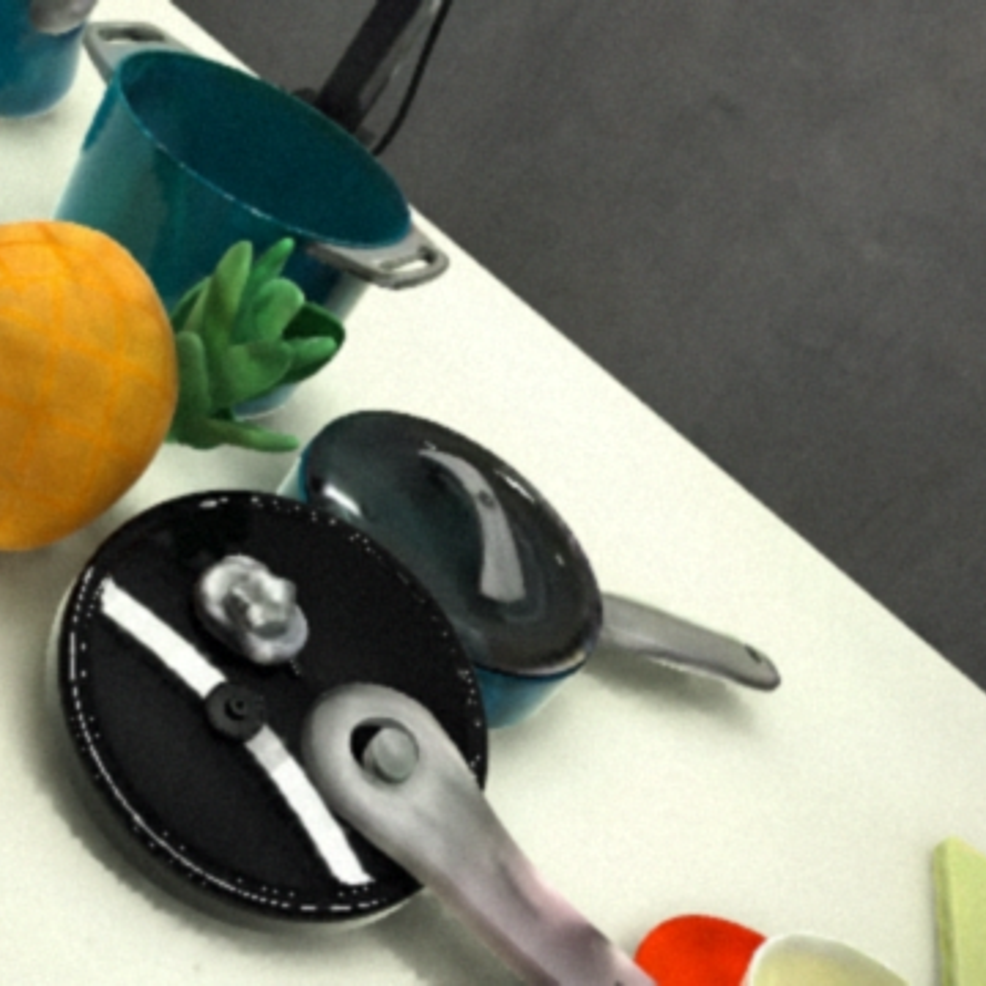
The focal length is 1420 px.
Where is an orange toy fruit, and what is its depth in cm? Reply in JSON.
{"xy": [12, 324], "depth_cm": 34.1}
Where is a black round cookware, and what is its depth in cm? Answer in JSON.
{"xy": [234, 691], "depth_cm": 35.2}
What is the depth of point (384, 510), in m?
0.46
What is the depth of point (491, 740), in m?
0.45
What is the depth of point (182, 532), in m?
0.38
